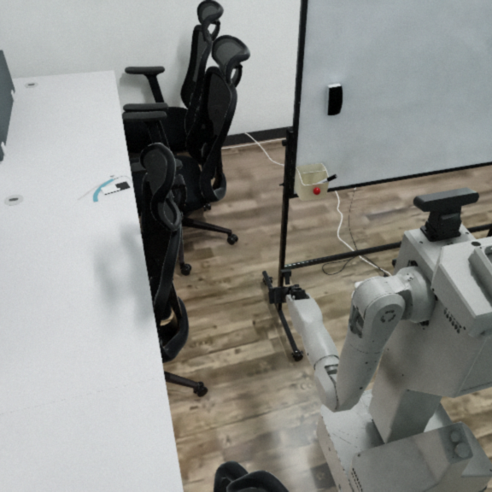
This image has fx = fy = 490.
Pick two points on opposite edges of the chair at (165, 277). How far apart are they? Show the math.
Actual size ~ 84.0 cm
Edges: (162, 143), (168, 362)
Size in the image = sqrt((168 - 162)**2 + (362 - 143)**2) = 219 px
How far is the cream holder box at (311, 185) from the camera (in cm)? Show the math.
Actual size ~ 14.7 cm
Edges: (309, 164), (313, 199)
Size in the image = sqrt((313 - 309)**2 + (199 - 164)**2) = 35 px
Distance = focal length * actual size / size in the image = 490 * 14.7 / 35 = 205.8 cm
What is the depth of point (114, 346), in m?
1.626
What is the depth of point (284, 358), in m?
2.494
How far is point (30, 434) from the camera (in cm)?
139.4
